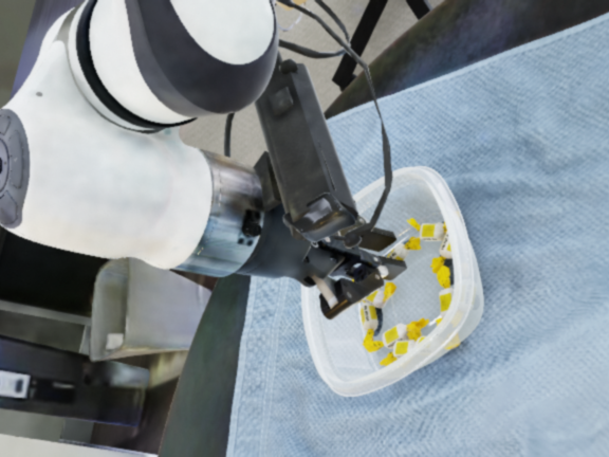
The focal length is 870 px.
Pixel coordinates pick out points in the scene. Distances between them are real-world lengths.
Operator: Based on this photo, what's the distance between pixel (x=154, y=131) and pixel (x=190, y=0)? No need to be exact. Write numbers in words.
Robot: thirteen centimetres
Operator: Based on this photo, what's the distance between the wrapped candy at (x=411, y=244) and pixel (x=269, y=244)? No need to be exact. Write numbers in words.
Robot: eighteen centimetres
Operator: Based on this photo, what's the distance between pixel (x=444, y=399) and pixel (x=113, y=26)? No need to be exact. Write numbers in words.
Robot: thirty-eight centimetres
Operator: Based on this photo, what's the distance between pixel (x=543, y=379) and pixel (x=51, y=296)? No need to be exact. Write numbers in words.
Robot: one hundred ninety-two centimetres
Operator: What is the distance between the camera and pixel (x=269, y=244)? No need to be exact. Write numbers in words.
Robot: sixty-two centimetres
